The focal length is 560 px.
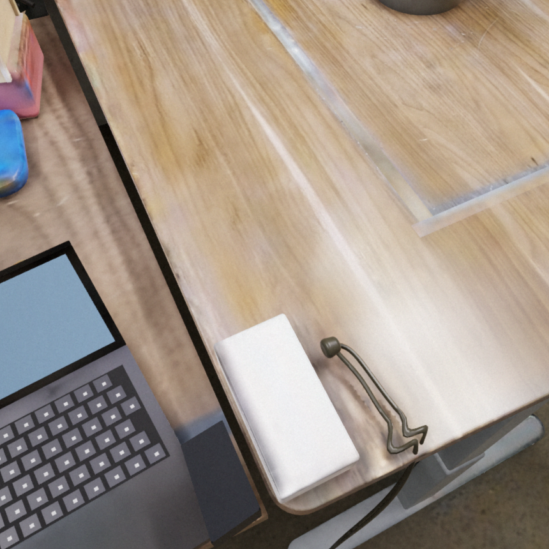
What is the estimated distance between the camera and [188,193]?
2.082ft

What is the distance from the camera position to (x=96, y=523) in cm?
52.1

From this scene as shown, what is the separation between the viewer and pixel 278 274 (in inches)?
22.83

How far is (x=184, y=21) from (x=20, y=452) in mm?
606

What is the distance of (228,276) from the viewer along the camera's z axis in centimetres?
57.8

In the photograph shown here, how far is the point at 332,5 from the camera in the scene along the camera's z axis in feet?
2.672

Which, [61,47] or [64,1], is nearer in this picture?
[64,1]

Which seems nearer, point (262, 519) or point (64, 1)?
point (262, 519)

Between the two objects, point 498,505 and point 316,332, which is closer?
point 316,332

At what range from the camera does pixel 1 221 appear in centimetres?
72.3

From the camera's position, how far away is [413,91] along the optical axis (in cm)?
72.0

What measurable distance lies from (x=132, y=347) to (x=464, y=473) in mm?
955

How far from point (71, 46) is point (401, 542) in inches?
62.42

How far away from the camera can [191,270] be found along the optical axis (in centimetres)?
58.2

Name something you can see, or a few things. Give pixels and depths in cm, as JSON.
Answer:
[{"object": "white power adapter box", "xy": [292, 427], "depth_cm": 45.2}]

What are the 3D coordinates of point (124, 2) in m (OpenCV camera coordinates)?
(-0.222, -0.404, 0.821)

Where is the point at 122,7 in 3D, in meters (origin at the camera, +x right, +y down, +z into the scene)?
(-0.223, -0.394, 0.815)

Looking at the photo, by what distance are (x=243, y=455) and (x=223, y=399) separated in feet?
0.484
